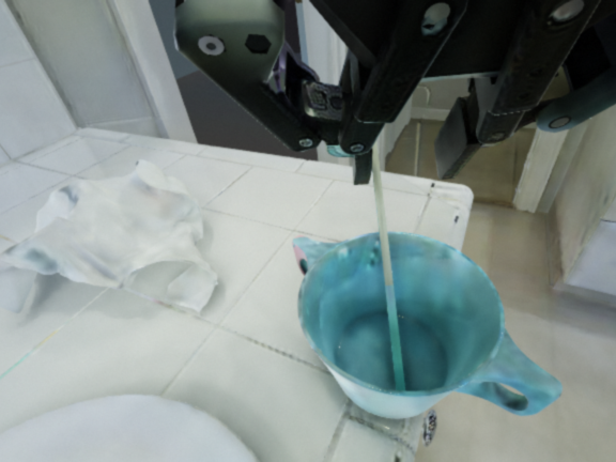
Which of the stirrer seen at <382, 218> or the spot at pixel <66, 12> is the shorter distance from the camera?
The stirrer seen at <382, 218>.
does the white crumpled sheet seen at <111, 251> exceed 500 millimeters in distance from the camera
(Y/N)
N.
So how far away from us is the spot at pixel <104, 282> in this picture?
23.4 centimeters.
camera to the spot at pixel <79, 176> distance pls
44.4 centimeters.
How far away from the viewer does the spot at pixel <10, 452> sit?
16.7 centimeters.
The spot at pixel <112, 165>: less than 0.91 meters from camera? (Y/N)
Y.
